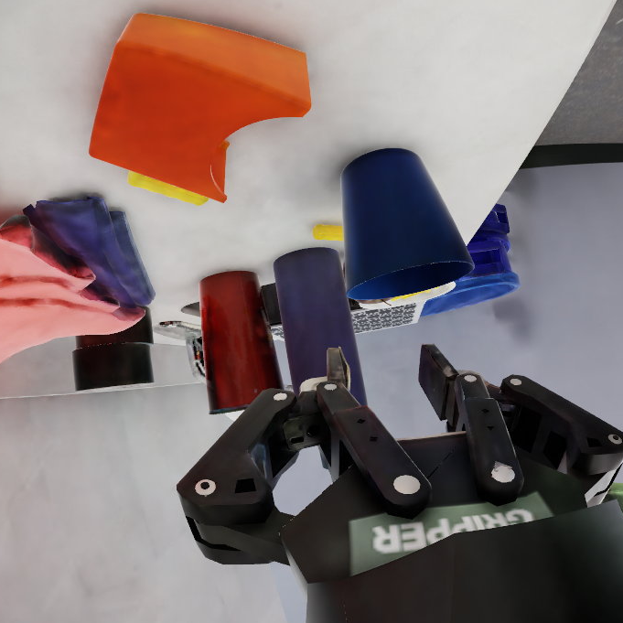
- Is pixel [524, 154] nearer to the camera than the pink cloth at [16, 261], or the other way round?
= pink cloth at [16, 261]
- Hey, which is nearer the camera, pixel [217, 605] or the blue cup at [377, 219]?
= blue cup at [377, 219]
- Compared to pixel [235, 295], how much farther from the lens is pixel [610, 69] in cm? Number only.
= 52.3
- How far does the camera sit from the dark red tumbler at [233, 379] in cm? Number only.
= 33.7
